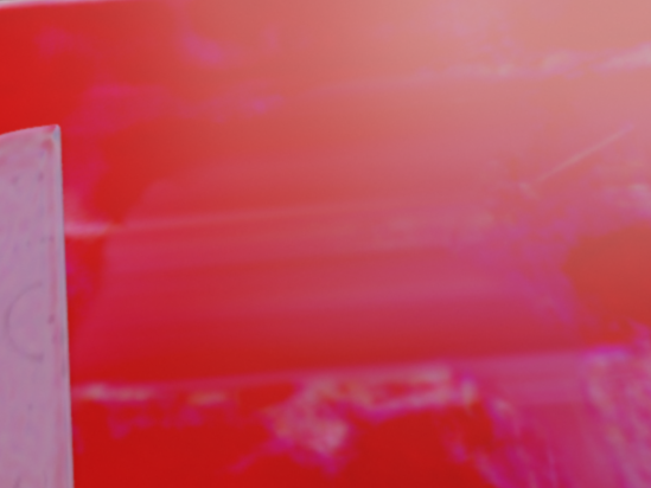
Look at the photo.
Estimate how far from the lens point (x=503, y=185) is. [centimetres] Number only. 20.2
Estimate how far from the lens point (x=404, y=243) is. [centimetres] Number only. 19.7
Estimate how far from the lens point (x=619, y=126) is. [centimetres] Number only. 20.7
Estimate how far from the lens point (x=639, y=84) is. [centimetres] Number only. 21.1
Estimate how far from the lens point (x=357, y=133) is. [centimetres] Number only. 20.7
